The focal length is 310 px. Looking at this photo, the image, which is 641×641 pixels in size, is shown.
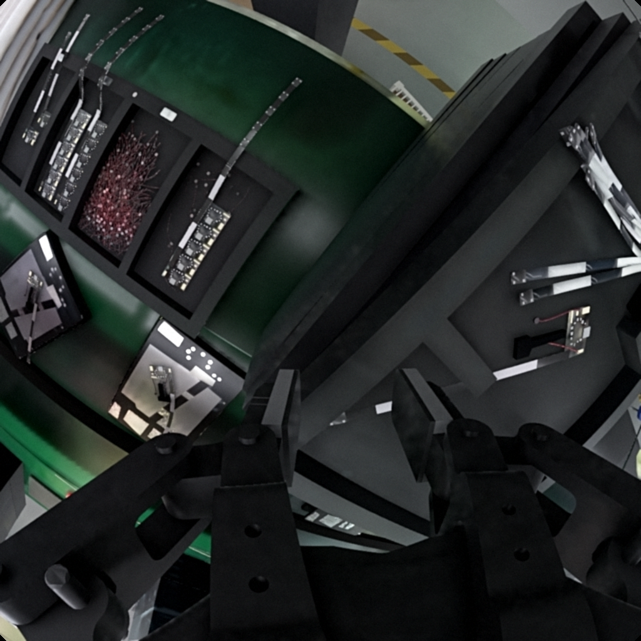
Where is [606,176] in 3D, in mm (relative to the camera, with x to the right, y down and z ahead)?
(155, -78, 103)

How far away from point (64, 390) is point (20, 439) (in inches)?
14.52

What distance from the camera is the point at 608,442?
59.5cm

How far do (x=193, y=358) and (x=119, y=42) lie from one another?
1.566 feet

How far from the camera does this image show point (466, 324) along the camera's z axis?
0.509 ft

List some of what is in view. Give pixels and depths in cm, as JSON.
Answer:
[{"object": "black parts tray", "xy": [192, 176], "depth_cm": 31.6}, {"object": "rectangular panel", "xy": [67, 315], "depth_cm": 36.4}, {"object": "cabled circuit board", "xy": [523, 347], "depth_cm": 15.6}]

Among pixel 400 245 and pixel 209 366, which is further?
pixel 209 366

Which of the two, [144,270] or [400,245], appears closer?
[400,245]

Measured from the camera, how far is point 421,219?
0.556 feet

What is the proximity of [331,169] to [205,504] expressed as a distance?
35.3 centimetres

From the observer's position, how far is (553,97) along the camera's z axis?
12.2 cm

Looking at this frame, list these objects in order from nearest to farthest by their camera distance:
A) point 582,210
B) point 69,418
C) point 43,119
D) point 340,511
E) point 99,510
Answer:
point 99,510 < point 582,210 < point 340,511 < point 43,119 < point 69,418

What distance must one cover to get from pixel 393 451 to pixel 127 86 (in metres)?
0.466

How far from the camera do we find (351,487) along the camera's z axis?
18.7 cm

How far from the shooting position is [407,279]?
14.3 centimetres

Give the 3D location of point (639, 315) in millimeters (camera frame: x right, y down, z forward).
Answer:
(238, -4, 143)

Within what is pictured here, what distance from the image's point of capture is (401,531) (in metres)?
0.189

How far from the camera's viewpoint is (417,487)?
20.0cm
